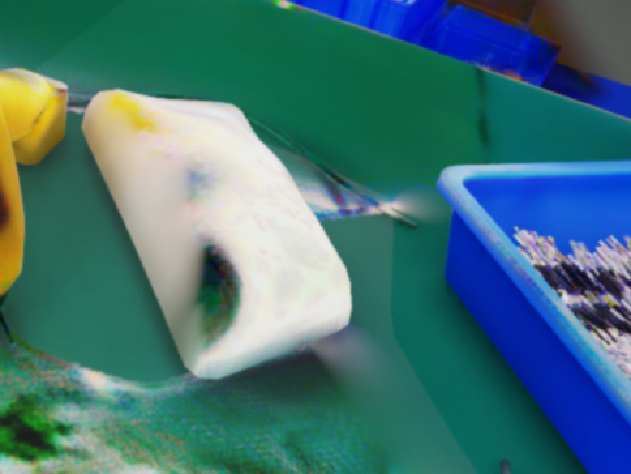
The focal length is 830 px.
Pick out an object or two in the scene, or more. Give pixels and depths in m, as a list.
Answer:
- white rounded block (218, 214): 0.431 m

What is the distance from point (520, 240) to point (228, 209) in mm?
195

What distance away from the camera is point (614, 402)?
380 mm

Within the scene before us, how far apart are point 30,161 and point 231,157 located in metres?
0.142

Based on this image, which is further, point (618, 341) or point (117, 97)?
point (117, 97)

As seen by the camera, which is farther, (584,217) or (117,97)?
(584,217)

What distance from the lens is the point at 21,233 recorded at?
1.302ft

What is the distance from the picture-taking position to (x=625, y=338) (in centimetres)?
47.1

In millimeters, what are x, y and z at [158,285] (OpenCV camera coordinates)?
(-82, 25, 431)

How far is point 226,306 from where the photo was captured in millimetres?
394

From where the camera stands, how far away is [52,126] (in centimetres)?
52.5

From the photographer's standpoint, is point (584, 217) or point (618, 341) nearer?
point (618, 341)

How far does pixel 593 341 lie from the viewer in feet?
1.309

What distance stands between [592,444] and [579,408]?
0.019 metres

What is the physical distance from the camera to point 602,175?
548 mm

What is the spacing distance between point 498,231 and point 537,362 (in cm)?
7.4

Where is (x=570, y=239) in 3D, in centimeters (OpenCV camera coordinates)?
(17.5, 0.2, 56.6)

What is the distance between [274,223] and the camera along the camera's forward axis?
1.442 ft
